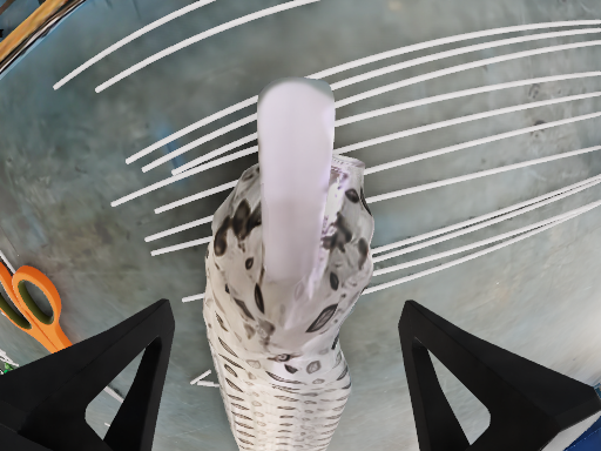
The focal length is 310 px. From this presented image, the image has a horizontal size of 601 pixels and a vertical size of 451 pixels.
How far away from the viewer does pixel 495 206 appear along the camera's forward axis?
0.498ft

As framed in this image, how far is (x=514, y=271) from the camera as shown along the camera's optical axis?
0.18 meters

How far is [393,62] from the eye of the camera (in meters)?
0.11

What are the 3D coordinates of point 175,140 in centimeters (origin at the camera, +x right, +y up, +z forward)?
(-5.4, 3.7, 12.4)

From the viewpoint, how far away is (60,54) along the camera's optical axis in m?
0.10

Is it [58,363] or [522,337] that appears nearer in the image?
[58,363]

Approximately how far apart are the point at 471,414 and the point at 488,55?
0.41m

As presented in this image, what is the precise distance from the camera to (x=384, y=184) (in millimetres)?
142

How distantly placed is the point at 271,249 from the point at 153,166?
0.223 ft

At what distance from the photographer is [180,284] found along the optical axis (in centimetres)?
16.6

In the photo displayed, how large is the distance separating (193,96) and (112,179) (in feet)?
0.19

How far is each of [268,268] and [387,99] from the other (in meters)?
0.08

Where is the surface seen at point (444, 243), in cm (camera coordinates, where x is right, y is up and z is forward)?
(8.0, -1.0, 16.2)

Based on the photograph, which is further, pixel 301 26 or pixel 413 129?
pixel 413 129

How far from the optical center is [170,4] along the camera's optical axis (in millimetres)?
94

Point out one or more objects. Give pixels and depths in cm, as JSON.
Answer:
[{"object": "long white tube", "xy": [343, 120], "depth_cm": 12.2}, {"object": "orange scissors", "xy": [14, 287], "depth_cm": 15.0}]

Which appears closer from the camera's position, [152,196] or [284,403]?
[152,196]

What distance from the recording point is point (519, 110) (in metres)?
0.12
